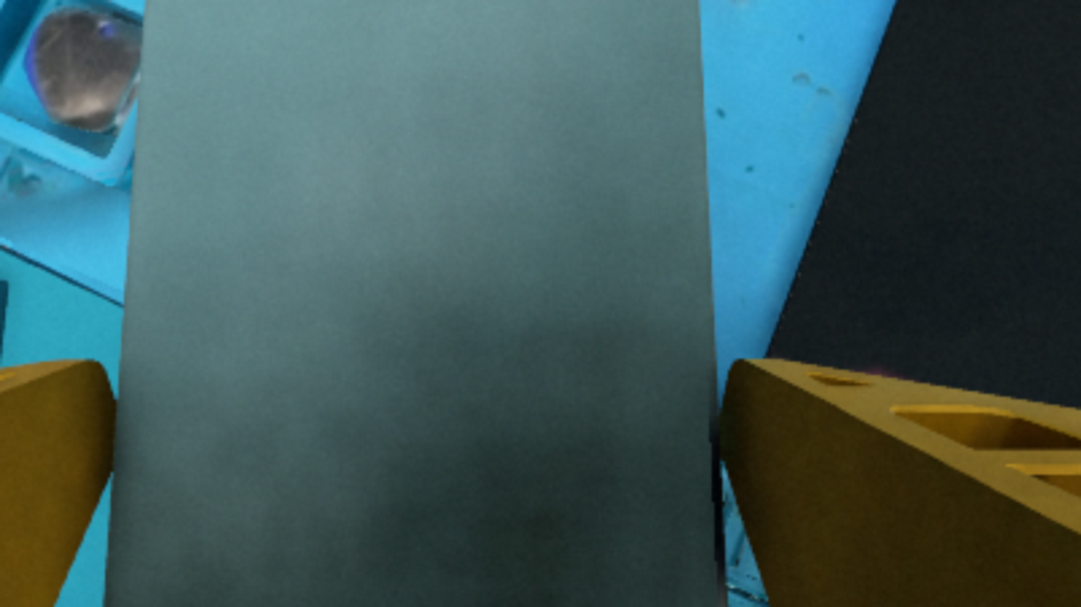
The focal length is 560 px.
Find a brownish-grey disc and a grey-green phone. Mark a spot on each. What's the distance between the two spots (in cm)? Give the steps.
Brownish-grey disc: at (84, 84), depth: about 13.8 cm
Grey-green phone: at (483, 176), depth: about 7.5 cm
Gap in the image plane: about 10.0 cm
Depth gap = 13.8 - 7.5 = 6.3 cm
Distance = sqrt(gap in the image plane^2 + depth gap^2) = sqrt(10.0^2 + 6.3^2) = 11.8 cm
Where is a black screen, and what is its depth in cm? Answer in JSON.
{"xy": [985, 87], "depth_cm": 14.3}
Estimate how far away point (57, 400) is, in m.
0.065
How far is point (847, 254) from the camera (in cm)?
13.8
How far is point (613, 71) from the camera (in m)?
0.077
